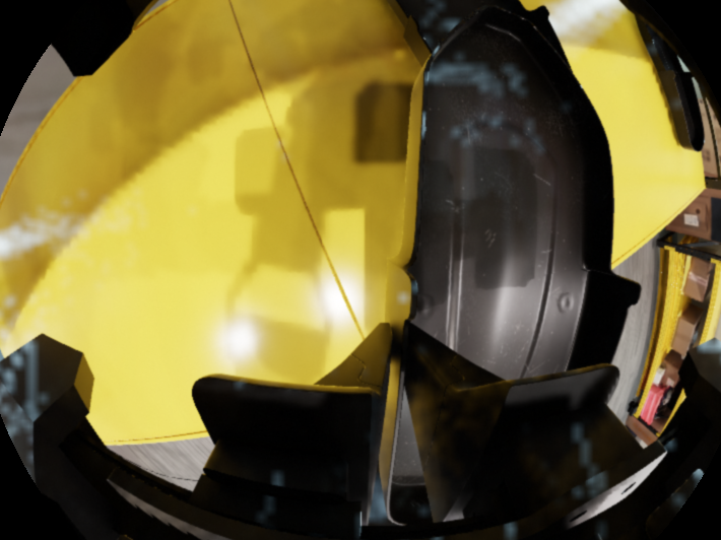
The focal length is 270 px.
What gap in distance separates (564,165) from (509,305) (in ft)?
0.31

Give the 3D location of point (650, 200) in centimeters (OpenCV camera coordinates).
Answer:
(45.6, -11.4, 23.7)

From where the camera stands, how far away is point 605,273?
0.12 meters

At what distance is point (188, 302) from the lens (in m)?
0.22

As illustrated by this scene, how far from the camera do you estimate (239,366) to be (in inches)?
9.61

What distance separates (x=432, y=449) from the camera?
5.9 centimetres

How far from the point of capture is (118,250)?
203 mm

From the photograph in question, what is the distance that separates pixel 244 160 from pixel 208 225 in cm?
6.4

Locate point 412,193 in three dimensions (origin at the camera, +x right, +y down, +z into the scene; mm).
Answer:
(20, -29, 99)

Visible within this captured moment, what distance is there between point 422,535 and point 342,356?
0.739 feet

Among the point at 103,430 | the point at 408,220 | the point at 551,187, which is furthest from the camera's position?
the point at 103,430

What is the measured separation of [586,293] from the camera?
0.13 m

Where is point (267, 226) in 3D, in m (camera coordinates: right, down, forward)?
(-0.077, -0.036, 0.214)

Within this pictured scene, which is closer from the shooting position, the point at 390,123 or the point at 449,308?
the point at 449,308

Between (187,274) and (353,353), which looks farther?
(187,274)

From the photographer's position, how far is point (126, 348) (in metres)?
0.23

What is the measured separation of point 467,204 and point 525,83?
0.10 meters

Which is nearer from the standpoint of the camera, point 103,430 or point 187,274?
point 187,274

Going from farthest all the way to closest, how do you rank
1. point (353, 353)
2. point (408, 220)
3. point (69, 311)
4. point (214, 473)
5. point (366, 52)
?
point (69, 311) → point (366, 52) → point (408, 220) → point (353, 353) → point (214, 473)

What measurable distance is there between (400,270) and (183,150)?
227 millimetres

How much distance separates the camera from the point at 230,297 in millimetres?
226

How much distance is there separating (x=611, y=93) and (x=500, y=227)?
0.35 m

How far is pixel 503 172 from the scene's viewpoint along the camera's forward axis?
125 millimetres
